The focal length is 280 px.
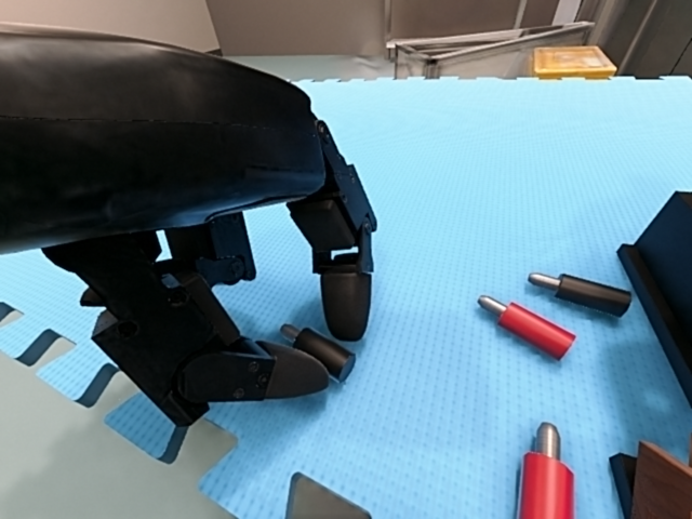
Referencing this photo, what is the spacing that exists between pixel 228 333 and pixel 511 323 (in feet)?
0.391

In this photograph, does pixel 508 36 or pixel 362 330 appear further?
pixel 508 36

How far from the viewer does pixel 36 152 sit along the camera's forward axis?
0.045 meters

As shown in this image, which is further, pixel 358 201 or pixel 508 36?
pixel 508 36

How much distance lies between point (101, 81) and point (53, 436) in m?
0.668

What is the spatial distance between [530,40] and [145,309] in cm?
174.5

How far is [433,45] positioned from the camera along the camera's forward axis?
5.183 feet

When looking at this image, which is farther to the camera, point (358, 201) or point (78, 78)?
point (358, 201)

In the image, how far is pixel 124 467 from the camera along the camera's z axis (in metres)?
0.418

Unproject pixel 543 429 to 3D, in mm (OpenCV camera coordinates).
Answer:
(69, 59, 99)

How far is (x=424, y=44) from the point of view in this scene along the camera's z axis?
1585 mm

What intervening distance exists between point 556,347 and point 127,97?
15.9 centimetres

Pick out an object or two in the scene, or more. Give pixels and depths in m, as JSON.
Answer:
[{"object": "red peg", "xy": [551, 490], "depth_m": 0.084}, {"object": "black peg", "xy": [611, 301], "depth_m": 0.132}]

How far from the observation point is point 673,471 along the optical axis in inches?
2.91

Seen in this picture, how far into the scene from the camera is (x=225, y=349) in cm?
8.8

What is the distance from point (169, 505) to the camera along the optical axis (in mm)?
383

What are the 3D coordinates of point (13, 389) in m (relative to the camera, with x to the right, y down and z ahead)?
(-0.606, 0.238, 0.519)

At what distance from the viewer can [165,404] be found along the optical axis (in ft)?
0.249
